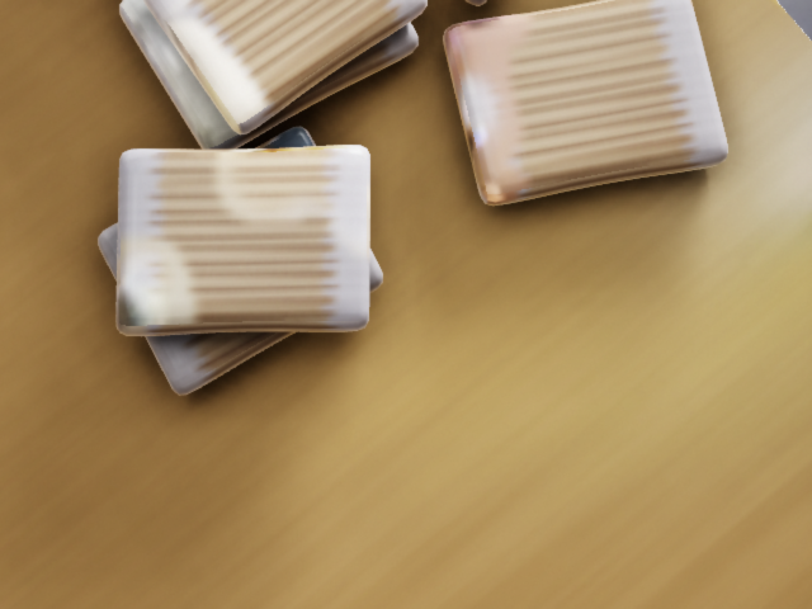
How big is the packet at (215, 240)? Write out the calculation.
Physical size ~ 7.2 cm
Edges: (118, 242), (370, 238)
Size in the image = sqrt((370 - 118)**2 + (242 - 238)**2) = 252 px
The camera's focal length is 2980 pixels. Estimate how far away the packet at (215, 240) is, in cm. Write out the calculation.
Depth = focal length * physical size / size in the image = 2980 * 7.2 / 252 = 85.1 cm
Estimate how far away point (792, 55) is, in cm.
90.2
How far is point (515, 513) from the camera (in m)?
0.88
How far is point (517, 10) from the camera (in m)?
0.90
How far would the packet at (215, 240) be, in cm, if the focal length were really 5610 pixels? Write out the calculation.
Depth = focal length * physical size / size in the image = 5610 * 7.2 / 252 = 160.3 cm
